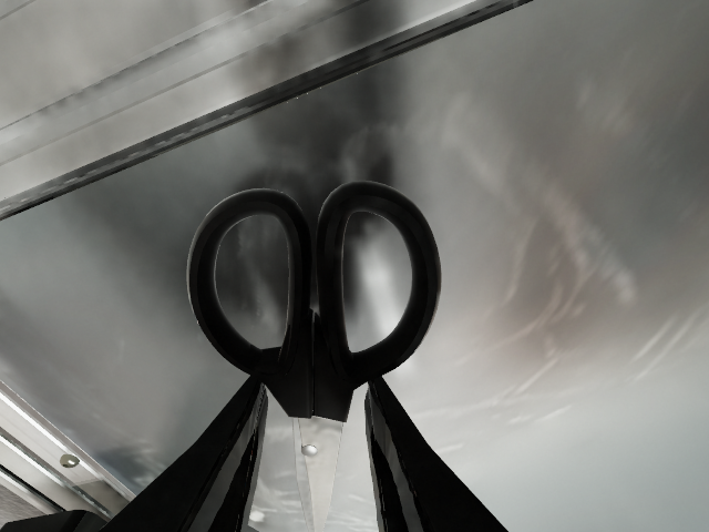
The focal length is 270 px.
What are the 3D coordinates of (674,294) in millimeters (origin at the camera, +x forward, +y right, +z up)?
(127, 131, -12)

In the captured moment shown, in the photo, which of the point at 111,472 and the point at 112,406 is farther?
the point at 111,472

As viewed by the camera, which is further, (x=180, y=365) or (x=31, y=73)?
(x=180, y=365)

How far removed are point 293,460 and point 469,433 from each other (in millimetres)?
104

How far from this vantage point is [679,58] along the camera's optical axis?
0.089 m

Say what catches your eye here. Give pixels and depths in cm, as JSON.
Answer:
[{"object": "black scissors", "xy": [302, 381], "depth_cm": 8.3}]

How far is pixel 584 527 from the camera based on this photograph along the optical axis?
212mm

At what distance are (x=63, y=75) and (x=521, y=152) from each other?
146 millimetres

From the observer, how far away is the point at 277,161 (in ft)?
0.295

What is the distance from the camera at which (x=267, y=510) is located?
0.183 meters

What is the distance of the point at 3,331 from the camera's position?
10.9cm

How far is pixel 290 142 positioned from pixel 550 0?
8.1 centimetres

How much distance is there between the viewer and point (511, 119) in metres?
0.092

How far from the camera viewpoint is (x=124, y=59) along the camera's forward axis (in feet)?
0.239

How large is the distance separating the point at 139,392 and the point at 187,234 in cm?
9.7

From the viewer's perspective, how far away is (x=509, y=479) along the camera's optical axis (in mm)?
181

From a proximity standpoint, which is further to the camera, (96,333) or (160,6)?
(96,333)

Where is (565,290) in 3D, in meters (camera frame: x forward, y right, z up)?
(0.122, 0.086, -0.010)
